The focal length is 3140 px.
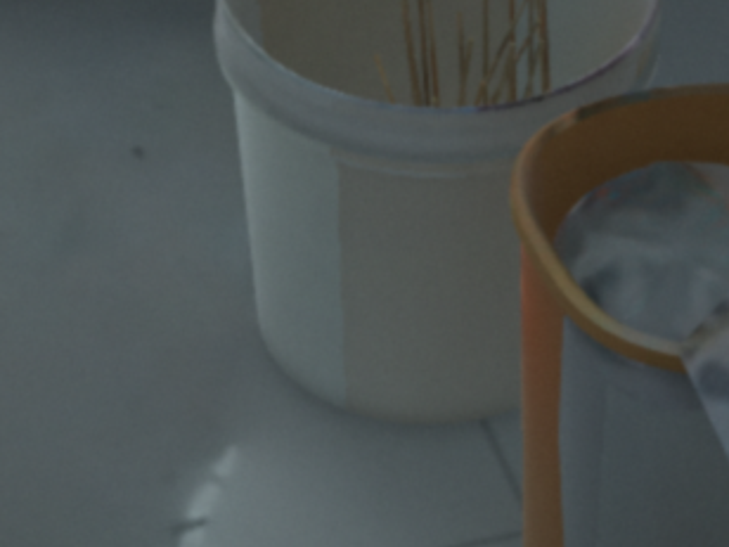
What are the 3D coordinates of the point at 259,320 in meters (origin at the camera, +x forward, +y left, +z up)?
(2.417, 0.081, -0.036)

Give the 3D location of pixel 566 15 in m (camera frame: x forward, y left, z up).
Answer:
(2.378, -0.153, 0.195)

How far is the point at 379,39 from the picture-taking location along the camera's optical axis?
243.5 cm

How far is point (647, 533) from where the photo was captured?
78.50 inches

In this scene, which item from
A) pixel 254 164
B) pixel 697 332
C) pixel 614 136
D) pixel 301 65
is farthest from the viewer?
pixel 301 65

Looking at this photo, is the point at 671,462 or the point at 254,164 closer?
the point at 671,462

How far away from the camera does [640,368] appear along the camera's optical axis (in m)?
1.92

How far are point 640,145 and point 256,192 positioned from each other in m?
0.32

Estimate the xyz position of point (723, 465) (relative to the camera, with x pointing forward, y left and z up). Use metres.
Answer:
(1.953, -0.222, -0.119)

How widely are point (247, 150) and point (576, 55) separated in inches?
11.11

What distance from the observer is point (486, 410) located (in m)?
2.34

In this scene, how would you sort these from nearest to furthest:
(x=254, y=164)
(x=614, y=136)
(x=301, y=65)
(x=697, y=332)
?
(x=697, y=332), (x=614, y=136), (x=254, y=164), (x=301, y=65)

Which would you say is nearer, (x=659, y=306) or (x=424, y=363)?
(x=659, y=306)

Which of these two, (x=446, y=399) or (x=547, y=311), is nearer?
(x=547, y=311)

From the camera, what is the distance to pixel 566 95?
2.13 metres

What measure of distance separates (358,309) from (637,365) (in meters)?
0.39

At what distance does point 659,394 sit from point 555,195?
0.22m

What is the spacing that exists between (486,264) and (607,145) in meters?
0.17

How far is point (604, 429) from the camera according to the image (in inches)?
77.17

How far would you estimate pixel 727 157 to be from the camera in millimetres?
2131

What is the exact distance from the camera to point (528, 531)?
215.9cm

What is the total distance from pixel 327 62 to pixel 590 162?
382 millimetres

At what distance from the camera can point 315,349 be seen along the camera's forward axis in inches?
91.52
